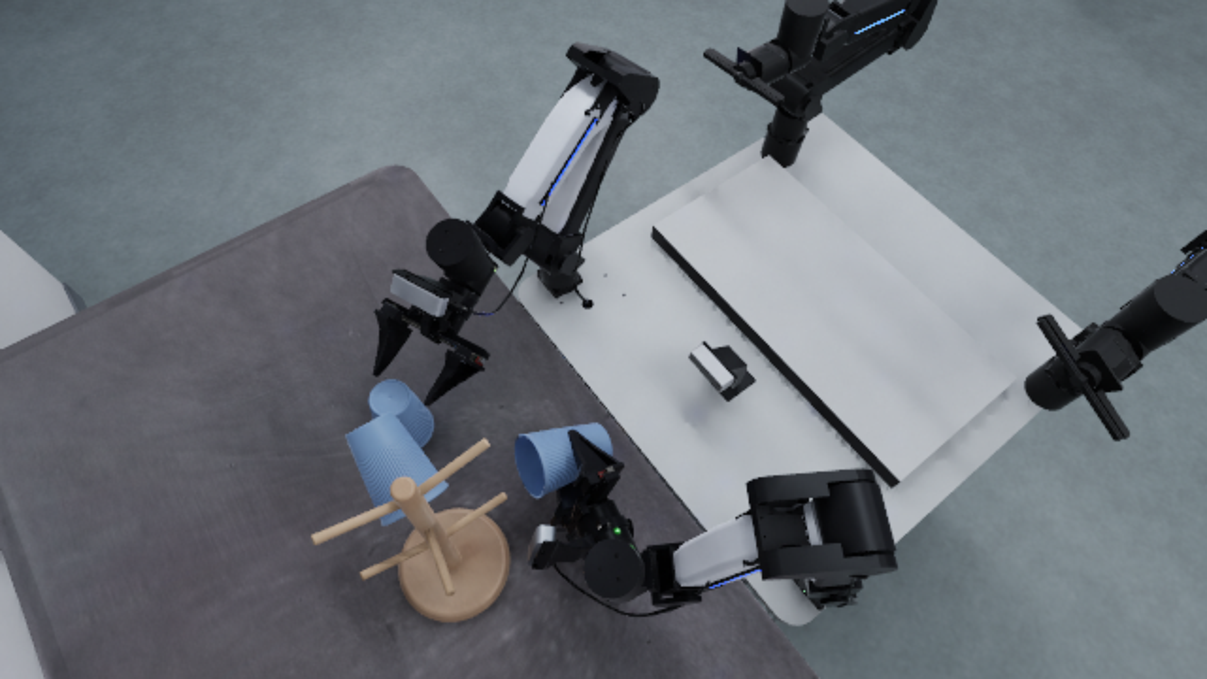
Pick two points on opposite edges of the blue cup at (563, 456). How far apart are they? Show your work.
Physical size ≈ 6.8 cm
Edge pixels: (559, 428), (568, 482)
Apparent size = √((568 − 559)² + (482 − 428)²) = 55 px
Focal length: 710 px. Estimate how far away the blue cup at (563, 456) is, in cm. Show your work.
Depth = focal length × physical size ÷ apparent size = 710 × 6.8 ÷ 55 = 87.8 cm
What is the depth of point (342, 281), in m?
1.162
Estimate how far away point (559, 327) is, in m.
1.139
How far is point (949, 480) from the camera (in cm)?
104.2
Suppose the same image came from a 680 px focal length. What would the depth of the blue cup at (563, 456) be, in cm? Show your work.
Depth = focal length × physical size ÷ apparent size = 680 × 6.8 ÷ 55 = 84.1 cm
